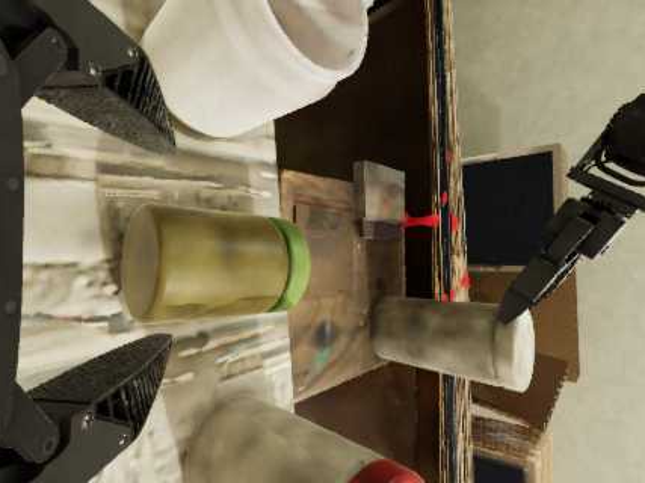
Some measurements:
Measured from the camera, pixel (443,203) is 61 centimeters away.
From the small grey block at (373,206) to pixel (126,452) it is 41 centimeters.
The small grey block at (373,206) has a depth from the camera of 52 centimeters.
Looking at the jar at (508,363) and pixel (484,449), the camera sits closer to the jar at (508,363).
